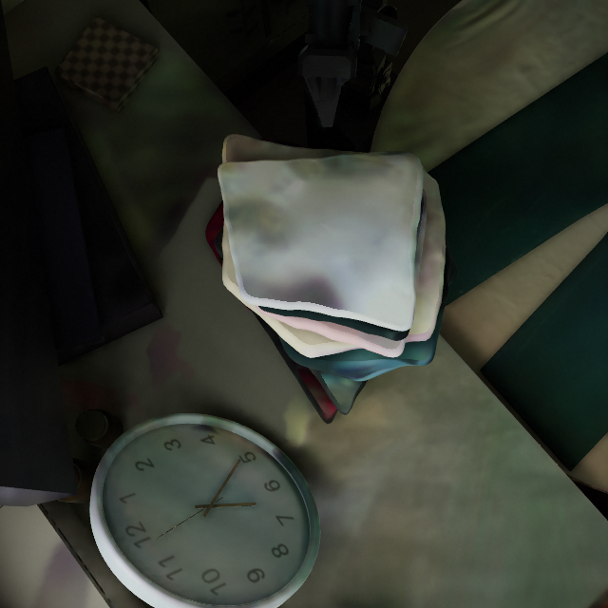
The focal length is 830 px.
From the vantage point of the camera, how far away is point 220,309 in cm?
128.5

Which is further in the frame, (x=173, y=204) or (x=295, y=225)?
(x=173, y=204)

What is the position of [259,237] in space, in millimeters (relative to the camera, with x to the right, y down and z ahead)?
(-53, -80, 1000)

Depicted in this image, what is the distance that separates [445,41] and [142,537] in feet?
3.155

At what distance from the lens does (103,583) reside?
110.1 cm

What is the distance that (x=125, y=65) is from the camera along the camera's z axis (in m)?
1.368

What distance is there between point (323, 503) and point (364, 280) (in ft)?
1.325

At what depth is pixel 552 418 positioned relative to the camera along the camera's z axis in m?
1.264

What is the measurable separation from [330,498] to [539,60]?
821 mm

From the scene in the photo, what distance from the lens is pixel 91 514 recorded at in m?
1.025

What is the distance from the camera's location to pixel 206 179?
4.402 feet

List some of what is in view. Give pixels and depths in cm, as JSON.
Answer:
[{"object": "round white clock", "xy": [189, 504], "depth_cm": 108.6}, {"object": "brown checkered flat square", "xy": [121, 68], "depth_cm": 136.7}, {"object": "dark jar", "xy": [91, 427], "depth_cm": 115.6}, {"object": "flat black box", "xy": [45, 100], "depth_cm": 128.8}]

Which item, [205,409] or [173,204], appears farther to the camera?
[173,204]

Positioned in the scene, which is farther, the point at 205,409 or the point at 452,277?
the point at 205,409

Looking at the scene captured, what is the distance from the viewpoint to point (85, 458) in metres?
1.235

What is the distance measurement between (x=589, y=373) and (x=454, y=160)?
40.7cm

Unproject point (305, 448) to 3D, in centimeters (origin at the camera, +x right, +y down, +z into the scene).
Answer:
(0.2, 21.4, 122.6)

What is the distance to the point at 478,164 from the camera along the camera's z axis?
137.4 cm
